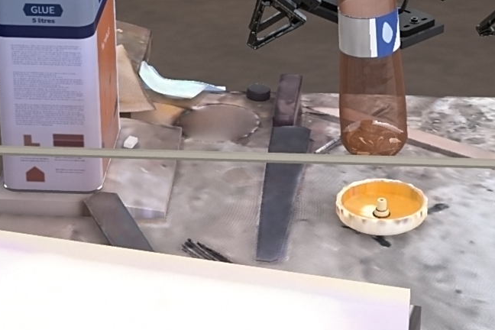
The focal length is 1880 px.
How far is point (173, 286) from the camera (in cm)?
159.0
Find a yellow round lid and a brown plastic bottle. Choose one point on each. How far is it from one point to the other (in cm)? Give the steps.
Yellow round lid: pixel (405, 210), depth ≈ 210.2 cm
Brown plastic bottle: pixel (367, 54), depth ≈ 214.1 cm
Offset in the image plane ≈ 18.1 cm
Depth offset = 214.1 − 210.2 = 3.9 cm
Total distance = √(offset in the image plane² + depth offset²) = √(18.1² + 3.9²) = 18.5 cm
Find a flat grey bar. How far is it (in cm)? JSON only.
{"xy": [111, 215], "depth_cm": 206.4}
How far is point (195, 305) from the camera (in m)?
1.562
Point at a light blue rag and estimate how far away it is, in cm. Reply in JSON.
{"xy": [157, 84], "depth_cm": 238.1}
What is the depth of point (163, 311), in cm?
155.4
